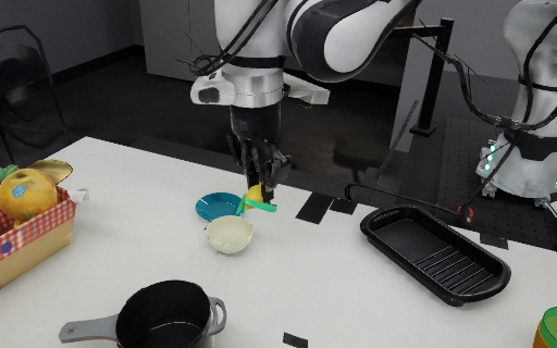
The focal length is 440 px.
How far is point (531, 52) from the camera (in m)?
0.831
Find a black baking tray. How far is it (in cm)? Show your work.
Position in the image: (440, 271)
Edges: (371, 213), (495, 295)
Span in the image = √((495 - 371)² + (295 - 213)²) = 149 px
Physical span ≈ 25.0 cm
Distance from the camera = focal length · physical span / span in the image = 440 · 25.0 / 149 = 73.8 cm
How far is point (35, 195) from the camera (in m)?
0.685
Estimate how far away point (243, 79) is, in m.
0.589
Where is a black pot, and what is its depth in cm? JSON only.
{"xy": [185, 310], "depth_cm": 61.8}
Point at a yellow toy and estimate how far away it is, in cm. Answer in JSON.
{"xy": [252, 196], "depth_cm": 72.1}
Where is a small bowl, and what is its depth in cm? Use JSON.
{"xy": [231, 232], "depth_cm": 80.8}
